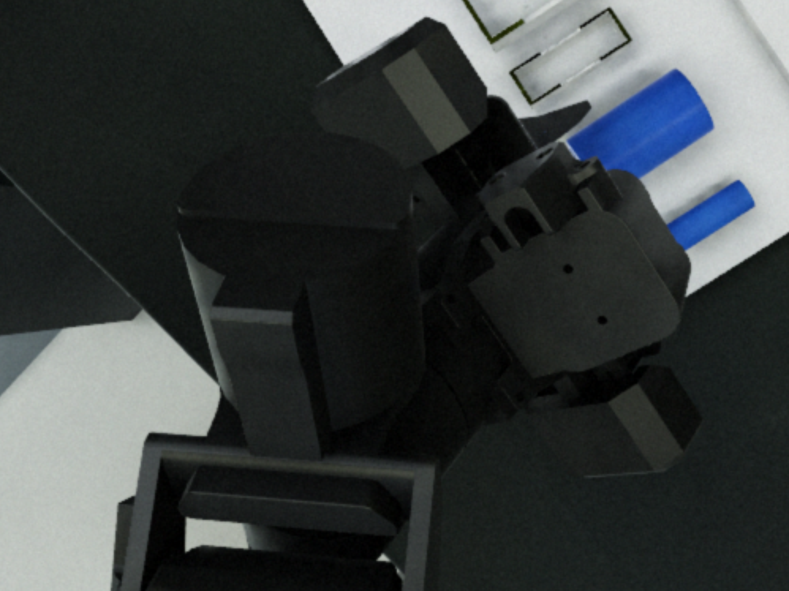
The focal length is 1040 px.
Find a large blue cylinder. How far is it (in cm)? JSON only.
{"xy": [645, 130], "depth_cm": 44.8}
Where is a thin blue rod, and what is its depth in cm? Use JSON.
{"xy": [718, 203], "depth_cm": 46.3}
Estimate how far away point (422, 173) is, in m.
0.37
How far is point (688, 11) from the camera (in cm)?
48.1
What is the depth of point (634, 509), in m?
0.48
